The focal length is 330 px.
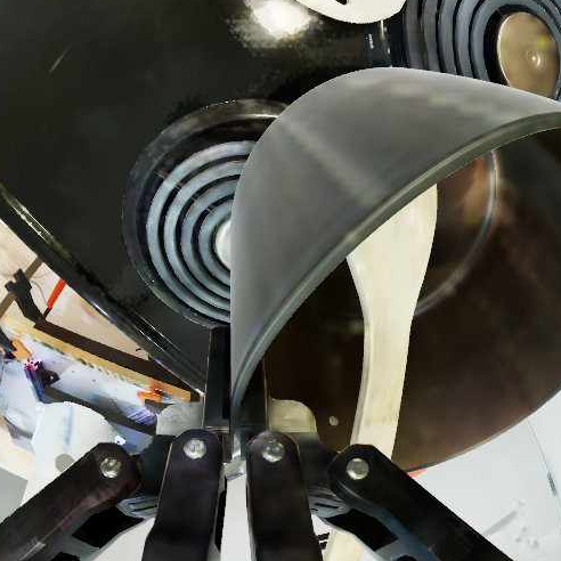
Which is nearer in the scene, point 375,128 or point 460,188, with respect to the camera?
point 375,128

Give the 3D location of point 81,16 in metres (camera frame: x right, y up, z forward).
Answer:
(-0.110, 0.159, 0.125)

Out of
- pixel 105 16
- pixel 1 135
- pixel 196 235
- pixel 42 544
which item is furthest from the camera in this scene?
pixel 196 235

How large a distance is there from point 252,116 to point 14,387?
0.693 m

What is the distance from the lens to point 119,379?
480mm

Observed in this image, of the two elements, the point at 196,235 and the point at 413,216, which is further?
the point at 196,235

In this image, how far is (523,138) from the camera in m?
0.116

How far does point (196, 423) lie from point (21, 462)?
4.449 feet

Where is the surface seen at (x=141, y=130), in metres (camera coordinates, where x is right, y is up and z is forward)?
(-0.082, 0.093, 0.175)

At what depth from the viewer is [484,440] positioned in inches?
5.75

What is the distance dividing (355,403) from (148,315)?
18.1 cm

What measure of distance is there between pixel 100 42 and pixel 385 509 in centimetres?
23.9

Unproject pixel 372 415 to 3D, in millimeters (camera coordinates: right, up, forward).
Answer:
(40, -57, 130)

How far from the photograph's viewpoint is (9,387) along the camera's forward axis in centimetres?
49.7

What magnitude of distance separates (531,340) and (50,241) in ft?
1.090

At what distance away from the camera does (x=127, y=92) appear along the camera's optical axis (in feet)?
0.523

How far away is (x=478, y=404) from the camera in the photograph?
162mm

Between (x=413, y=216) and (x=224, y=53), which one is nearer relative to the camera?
(x=413, y=216)

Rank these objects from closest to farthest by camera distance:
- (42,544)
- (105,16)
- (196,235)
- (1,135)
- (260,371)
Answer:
(42,544), (260,371), (105,16), (1,135), (196,235)

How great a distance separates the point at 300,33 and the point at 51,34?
0.490 feet

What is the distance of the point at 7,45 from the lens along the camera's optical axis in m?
0.121

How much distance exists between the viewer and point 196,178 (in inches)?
7.30

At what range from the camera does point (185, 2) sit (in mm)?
132
